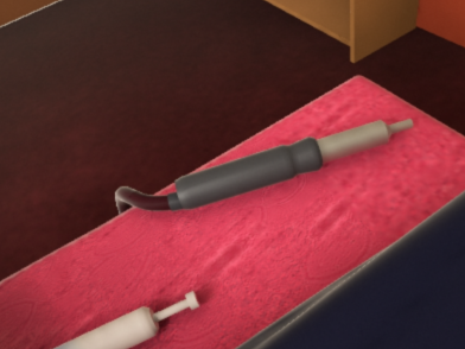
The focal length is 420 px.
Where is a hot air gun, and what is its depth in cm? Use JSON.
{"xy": [266, 173], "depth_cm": 34.4}
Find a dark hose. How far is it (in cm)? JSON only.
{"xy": [140, 202], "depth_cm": 36.0}
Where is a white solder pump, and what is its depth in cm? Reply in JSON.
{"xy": [135, 328], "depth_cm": 28.3}
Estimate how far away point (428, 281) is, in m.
0.177
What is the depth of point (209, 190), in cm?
34.4
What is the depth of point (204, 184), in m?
0.343
